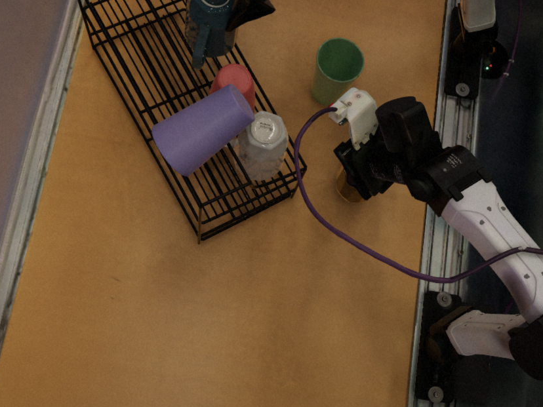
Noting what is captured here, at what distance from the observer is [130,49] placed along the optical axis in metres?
1.254

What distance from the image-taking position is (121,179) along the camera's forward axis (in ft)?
3.873

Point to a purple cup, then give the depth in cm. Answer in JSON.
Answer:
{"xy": [226, 112], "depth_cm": 88.9}

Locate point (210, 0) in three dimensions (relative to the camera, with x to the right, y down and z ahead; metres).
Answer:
(-0.086, -0.290, 0.943)

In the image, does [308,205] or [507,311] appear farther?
[507,311]

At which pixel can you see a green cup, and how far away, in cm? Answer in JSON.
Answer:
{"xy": [344, 66], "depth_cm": 123.2}

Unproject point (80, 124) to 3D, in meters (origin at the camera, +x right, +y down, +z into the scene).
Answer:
(-0.348, -0.143, 1.200)

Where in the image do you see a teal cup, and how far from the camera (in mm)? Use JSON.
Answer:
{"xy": [208, 0], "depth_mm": 943}

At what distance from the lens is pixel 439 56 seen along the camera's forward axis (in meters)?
1.351

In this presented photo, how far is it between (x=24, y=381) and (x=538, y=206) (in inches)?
39.86

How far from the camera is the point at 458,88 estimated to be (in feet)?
4.266

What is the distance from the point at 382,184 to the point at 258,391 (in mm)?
425

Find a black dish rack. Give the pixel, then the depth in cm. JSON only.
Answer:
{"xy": [282, 178], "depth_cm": 102.5}

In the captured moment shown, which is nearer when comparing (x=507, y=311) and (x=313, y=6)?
(x=507, y=311)

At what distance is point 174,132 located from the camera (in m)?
0.902

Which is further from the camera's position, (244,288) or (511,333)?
(244,288)

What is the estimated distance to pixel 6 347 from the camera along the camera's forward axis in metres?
1.075

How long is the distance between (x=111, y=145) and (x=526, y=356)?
798 mm

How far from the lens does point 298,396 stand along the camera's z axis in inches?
43.67

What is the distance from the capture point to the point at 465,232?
81.0 centimetres

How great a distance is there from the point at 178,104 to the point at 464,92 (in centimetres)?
57.3
